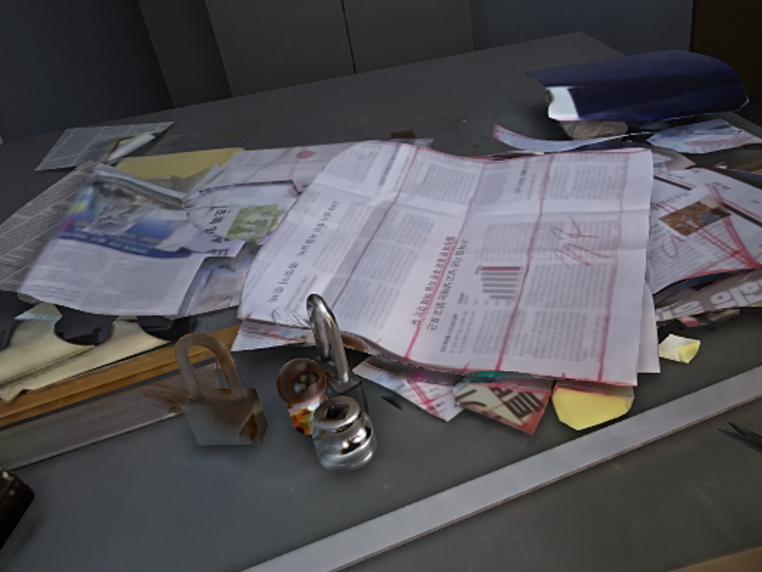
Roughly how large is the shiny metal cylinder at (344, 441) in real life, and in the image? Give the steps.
True size ≈ 5.3 cm
Endpoints: (332, 397), (353, 469)
Size in pixels = √((353 − 332)² + (469 − 397)²) = 75 px
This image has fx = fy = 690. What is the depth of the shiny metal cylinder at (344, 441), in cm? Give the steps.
Depth = focal length × true size ÷ size in pixels = 690 × 5.3 ÷ 75 = 48.8 cm
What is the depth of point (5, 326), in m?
0.720
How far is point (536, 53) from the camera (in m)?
1.302
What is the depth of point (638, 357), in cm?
52.7
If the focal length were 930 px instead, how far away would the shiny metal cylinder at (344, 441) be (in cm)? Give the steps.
Depth = focal length × true size ÷ size in pixels = 930 × 5.3 ÷ 75 = 65.7 cm
